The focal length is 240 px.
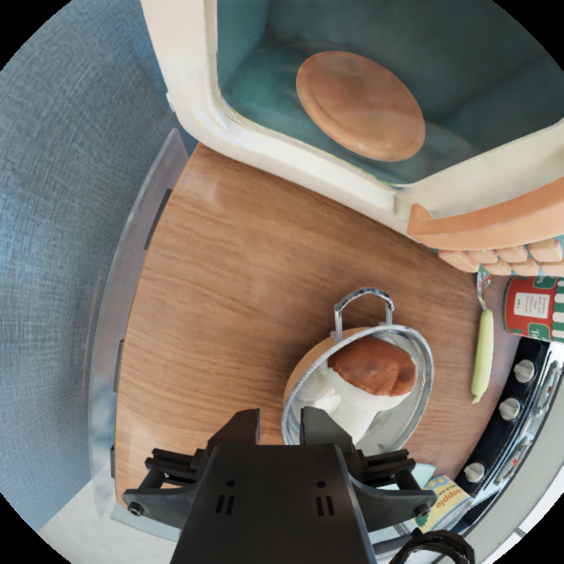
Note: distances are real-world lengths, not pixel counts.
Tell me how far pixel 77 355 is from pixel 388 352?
0.234 meters

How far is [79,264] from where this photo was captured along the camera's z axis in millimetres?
136

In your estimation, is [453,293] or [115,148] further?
[453,293]

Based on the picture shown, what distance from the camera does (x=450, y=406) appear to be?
169 mm

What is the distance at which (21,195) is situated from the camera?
0.069 metres

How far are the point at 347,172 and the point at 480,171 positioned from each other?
66 mm

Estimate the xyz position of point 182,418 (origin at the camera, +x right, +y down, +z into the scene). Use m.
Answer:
(-0.062, 0.085, 0.126)

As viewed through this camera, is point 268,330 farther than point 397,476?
Yes

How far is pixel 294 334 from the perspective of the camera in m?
0.137

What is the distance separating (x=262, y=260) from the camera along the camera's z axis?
0.132 m

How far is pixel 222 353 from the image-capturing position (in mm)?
129

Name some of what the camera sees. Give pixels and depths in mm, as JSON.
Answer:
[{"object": "spoon", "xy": [477, 382], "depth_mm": 162}]

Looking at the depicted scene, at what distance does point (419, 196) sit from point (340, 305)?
0.071 meters

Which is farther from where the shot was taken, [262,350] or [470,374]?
[470,374]

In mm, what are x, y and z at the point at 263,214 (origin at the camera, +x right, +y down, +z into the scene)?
(-11, -37, 131)

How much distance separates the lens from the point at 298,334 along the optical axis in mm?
137

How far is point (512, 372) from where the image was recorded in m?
0.187

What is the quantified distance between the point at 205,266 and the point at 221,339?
0.135ft
